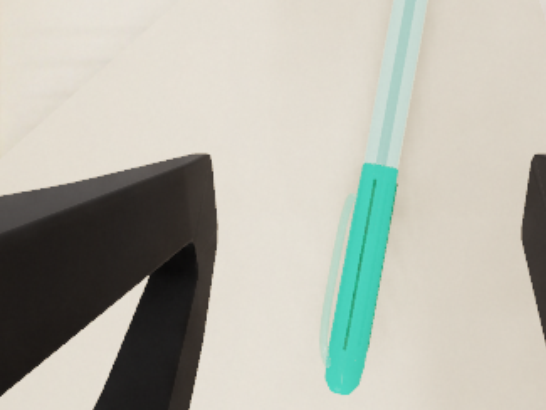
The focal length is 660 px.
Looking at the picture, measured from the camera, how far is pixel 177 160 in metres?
0.084

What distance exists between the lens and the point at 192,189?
0.082 metres

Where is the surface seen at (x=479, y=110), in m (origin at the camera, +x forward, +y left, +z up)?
(0.187, -0.060, 0.028)

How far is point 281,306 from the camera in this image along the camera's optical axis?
194 mm

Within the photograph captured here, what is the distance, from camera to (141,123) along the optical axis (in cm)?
19.7

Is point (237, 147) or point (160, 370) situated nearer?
point (160, 370)

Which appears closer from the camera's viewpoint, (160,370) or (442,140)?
(160,370)

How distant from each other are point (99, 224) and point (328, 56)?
147mm

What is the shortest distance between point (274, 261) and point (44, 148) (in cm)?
7.5

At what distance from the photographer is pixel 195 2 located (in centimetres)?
19.5

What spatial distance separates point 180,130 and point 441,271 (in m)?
0.086

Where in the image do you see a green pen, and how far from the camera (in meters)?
(357, 326), 0.179 meters

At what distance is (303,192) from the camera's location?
193 millimetres

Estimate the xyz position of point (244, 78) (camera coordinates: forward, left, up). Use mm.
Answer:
(194, 8, 38)

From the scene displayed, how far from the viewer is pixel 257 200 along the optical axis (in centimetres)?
19.4

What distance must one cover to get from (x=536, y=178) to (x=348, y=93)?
10.7 cm

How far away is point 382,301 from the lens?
0.191 m

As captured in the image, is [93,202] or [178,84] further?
[178,84]
